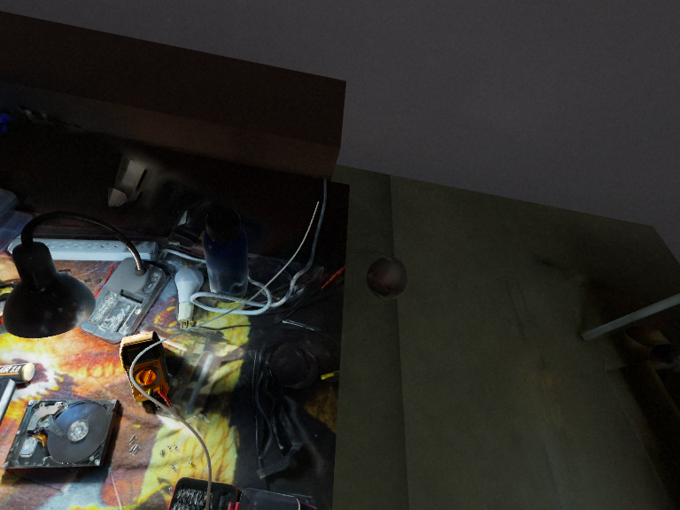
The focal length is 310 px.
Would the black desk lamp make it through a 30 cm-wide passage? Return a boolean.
true
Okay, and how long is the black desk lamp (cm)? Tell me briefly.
Somewhere around 27.8 cm.
